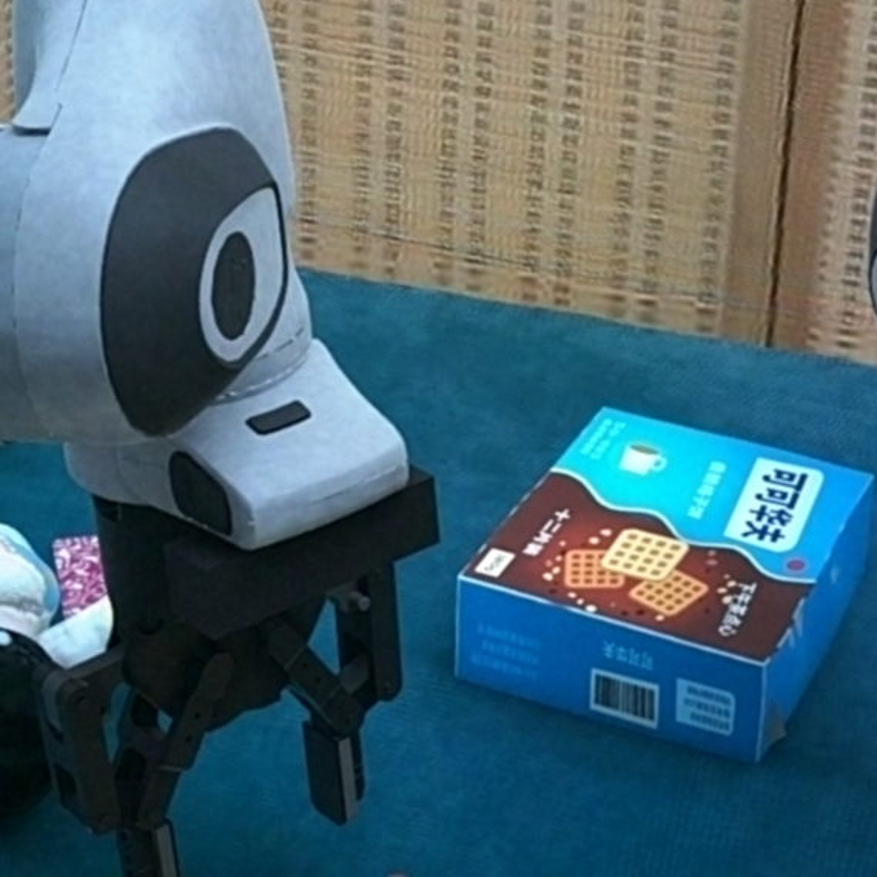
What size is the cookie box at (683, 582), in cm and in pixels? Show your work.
True size ~ 15.8 cm
Endpoints: (497, 530), (838, 626)
Size in the image = sqrt((838 - 497)**2 + (626 - 530)**2) = 354 px
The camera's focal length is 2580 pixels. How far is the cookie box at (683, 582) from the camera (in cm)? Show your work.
Depth = focal length * true size / size in the image = 2580 * 15.8 / 354 = 115.2 cm
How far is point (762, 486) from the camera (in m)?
1.188
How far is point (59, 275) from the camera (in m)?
0.723
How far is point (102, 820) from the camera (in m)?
0.888
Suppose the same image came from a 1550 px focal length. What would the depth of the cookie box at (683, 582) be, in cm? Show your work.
Depth = focal length * true size / size in the image = 1550 * 15.8 / 354 = 69.2 cm
